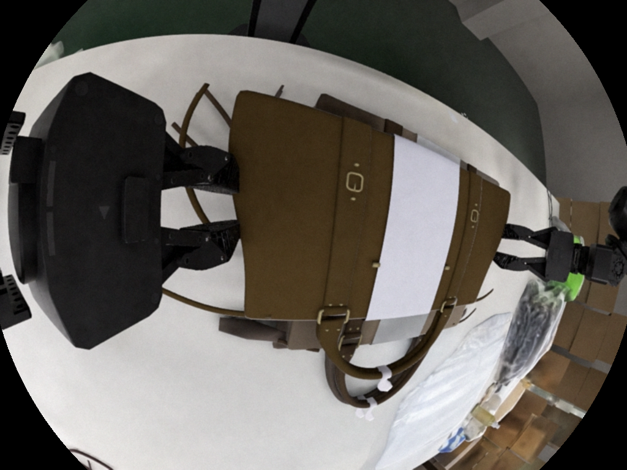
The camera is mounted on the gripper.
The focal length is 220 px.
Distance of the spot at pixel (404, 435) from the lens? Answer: Somewhere near 509 millimetres.
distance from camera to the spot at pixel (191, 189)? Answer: It's roughly 188 millimetres from the lens.
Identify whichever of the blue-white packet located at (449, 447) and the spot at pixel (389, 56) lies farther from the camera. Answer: The spot at pixel (389, 56) sits farther back.
